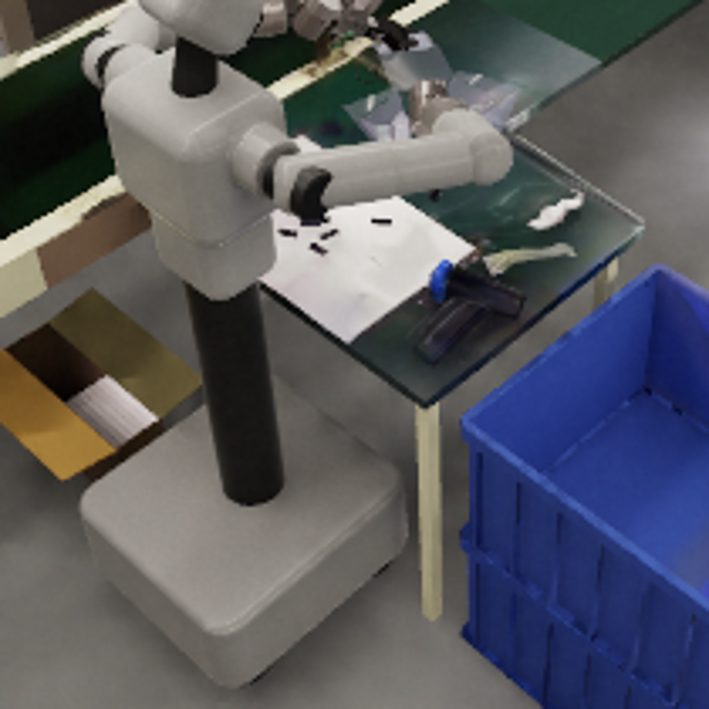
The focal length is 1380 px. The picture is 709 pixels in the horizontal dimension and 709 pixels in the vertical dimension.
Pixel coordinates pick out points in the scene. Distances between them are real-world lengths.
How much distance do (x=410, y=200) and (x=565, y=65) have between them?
557 mm

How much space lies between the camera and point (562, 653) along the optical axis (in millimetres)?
2576

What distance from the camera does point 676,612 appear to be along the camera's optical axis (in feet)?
7.181

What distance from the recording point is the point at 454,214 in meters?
2.631

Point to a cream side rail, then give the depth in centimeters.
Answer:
(96, 211), 268.8 centimeters

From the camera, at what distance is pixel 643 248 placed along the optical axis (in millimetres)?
3626

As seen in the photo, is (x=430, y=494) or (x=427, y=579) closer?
(x=430, y=494)

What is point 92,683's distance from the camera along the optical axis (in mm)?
2848

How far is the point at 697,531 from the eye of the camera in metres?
2.584

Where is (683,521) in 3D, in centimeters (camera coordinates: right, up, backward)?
(62.5, -31.5, -260.1)

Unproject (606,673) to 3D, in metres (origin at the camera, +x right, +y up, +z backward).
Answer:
(0.453, -0.569, -2.485)

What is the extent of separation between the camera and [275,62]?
3.009 metres

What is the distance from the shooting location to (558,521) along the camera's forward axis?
2.298m

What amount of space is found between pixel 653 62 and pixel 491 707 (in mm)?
2255

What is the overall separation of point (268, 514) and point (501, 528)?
0.516m

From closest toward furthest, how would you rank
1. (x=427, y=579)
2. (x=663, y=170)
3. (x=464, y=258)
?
(x=464, y=258), (x=427, y=579), (x=663, y=170)

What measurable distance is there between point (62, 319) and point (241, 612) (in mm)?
924

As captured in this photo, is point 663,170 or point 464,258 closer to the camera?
point 464,258
